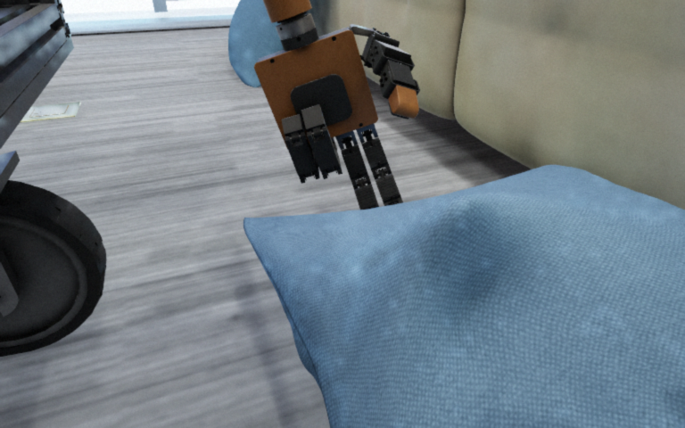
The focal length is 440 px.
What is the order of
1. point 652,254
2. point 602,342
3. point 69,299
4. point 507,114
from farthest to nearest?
1. point 507,114
2. point 69,299
3. point 652,254
4. point 602,342

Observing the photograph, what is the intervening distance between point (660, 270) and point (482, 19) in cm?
54.8

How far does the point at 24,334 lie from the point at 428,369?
39.9 cm

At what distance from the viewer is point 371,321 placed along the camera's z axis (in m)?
0.251

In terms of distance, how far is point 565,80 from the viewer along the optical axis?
56.1 centimetres

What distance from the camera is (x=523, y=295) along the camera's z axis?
248 millimetres

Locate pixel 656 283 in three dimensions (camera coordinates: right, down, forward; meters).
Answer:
(0.176, 0.039, 0.246)

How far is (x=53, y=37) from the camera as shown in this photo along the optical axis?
34.7 centimetres

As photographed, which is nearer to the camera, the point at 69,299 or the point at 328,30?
the point at 69,299

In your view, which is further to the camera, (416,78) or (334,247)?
(416,78)

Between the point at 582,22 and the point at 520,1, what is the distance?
0.363ft

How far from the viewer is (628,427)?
0.209 m

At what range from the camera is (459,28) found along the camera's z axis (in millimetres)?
763

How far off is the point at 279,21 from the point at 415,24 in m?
0.434

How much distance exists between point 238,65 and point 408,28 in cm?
61.0

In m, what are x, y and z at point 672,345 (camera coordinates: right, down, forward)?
(0.172, 0.068, 0.229)

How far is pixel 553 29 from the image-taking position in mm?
577

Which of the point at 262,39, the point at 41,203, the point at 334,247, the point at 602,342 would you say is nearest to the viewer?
the point at 602,342

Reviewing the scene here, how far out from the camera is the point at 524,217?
0.255m

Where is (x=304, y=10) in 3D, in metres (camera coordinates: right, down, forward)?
(-0.043, -0.231, 0.499)

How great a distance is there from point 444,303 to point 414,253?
0.106 ft

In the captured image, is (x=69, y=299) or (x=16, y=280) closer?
(x=16, y=280)

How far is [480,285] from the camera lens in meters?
0.248
